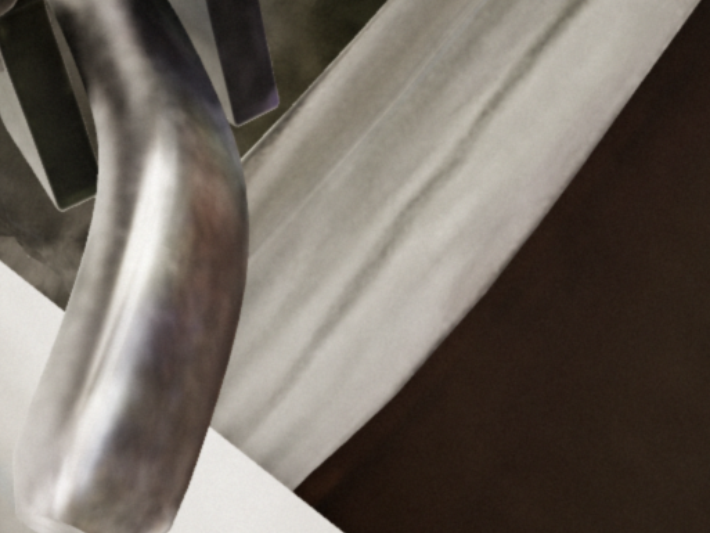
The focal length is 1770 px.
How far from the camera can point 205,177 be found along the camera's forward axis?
209 millimetres

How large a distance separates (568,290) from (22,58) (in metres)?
0.401

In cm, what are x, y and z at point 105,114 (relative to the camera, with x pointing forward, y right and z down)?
(21.2, -3.0, -1.8)

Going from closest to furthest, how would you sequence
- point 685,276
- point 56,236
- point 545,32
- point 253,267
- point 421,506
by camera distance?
1. point 253,267
2. point 545,32
3. point 421,506
4. point 685,276
5. point 56,236

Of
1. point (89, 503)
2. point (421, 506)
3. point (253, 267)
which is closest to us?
point (89, 503)

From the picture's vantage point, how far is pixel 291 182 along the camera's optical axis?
1.616ft

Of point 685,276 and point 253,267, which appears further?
point 685,276

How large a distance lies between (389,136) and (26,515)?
12.42 inches

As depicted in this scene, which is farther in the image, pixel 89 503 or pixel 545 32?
pixel 545 32

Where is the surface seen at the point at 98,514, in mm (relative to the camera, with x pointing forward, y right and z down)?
(191, -27, 26)

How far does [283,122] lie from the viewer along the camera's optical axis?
50.8 centimetres

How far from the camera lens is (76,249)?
2.707ft

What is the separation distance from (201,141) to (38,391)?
0.123 feet

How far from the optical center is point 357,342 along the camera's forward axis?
0.517 meters

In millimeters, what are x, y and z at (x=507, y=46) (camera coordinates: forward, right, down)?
(511, 44, -64)

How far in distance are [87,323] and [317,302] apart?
31.0 centimetres

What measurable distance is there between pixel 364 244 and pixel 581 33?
0.304 feet

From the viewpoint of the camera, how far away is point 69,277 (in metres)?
0.822

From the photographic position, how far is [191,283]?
0.663ft

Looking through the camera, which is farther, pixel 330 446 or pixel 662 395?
pixel 662 395

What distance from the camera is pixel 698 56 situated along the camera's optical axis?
0.597 metres

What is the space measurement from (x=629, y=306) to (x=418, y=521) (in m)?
0.107

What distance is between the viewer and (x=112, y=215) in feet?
0.661
